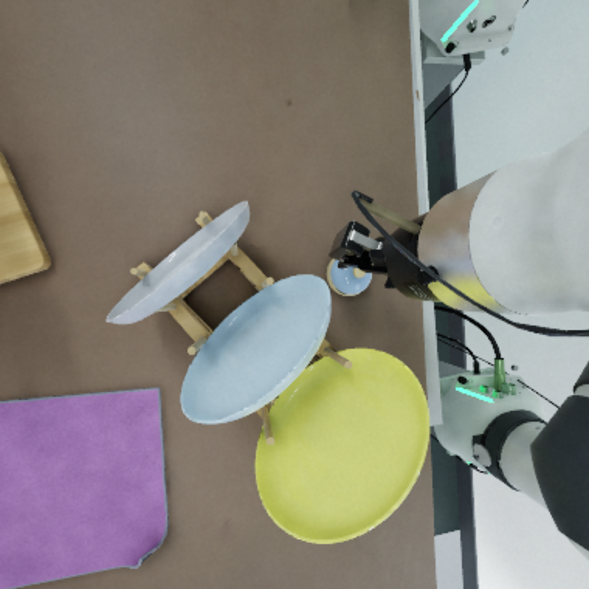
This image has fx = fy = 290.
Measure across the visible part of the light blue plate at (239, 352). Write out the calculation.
Physical size: about 18.0 cm
Edge pixels: (189, 419), (326, 283)
Size in the image = sqrt((326 - 189)^2 + (419 - 283)^2) = 193 px
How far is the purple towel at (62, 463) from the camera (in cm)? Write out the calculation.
Physical size: about 24.3 cm
Edge pixels: (56, 395), (72, 576)
Size in the image = sqrt((72 - 56)^2 + (576 - 395)^2) = 182 px
Depth = focal length * physical size / size in the image = 290 * 24.3 / 182 = 38.7 cm
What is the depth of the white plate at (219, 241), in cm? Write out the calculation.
Physical size: about 15.3 cm
Edge pixels: (115, 323), (249, 212)
Size in the image = sqrt((249 - 115)^2 + (323 - 212)^2) = 174 px
Depth = focal length * physical size / size in the image = 290 * 15.3 / 174 = 25.5 cm
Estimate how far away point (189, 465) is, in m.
0.409
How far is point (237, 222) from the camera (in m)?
0.254
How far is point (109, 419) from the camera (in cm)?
38.5
